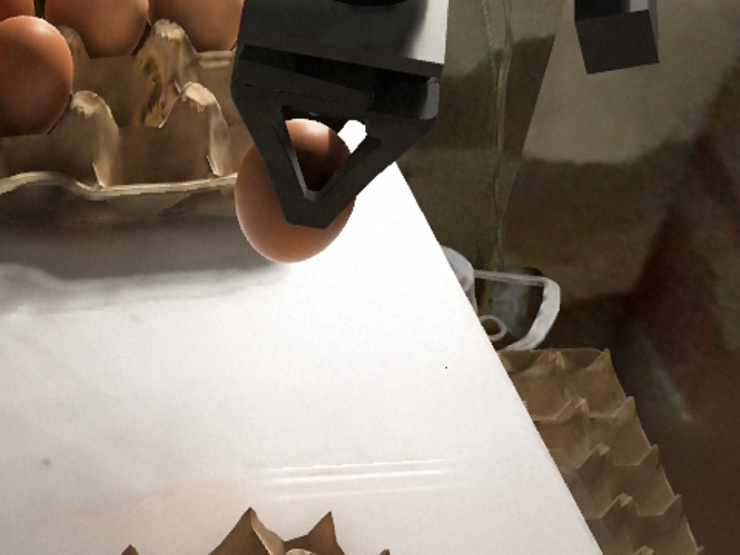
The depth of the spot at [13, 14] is 0.949 meters.
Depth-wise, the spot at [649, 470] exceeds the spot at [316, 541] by 0.789 meters.
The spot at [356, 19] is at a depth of 0.717 meters.
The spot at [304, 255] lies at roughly 0.813 meters from the camera.
